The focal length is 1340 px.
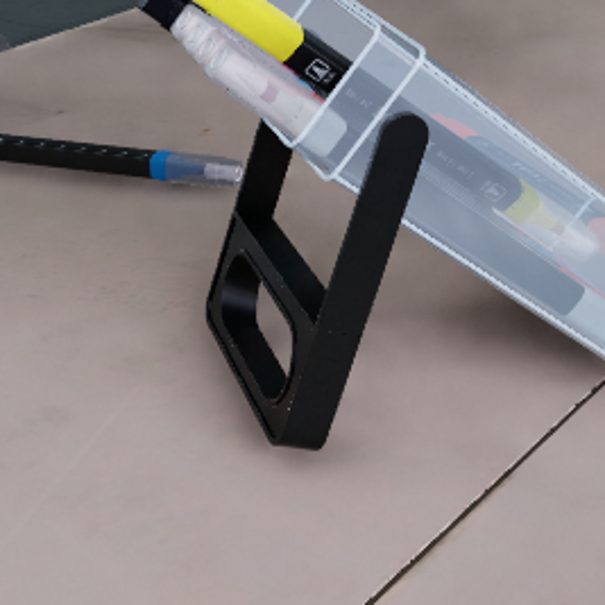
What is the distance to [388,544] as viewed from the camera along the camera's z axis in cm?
31.5

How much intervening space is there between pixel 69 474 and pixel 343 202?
7.45 inches

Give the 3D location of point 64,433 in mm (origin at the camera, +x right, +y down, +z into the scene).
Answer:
(-64, 35, 359)

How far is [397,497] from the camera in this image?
33.2 cm

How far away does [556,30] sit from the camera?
69.2cm

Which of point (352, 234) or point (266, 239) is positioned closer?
point (352, 234)

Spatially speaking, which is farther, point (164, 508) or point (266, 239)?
point (266, 239)

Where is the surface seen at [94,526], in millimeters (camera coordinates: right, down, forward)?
(-50, 54, 323)

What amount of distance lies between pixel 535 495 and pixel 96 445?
11.3 cm

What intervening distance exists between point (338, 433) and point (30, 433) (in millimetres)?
83

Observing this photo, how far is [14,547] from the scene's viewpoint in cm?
31.6

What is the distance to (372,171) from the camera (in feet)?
1.03

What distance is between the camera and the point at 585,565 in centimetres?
30.8

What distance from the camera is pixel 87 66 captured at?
659 millimetres

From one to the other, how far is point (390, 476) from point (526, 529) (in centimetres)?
3.7

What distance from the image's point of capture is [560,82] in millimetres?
615
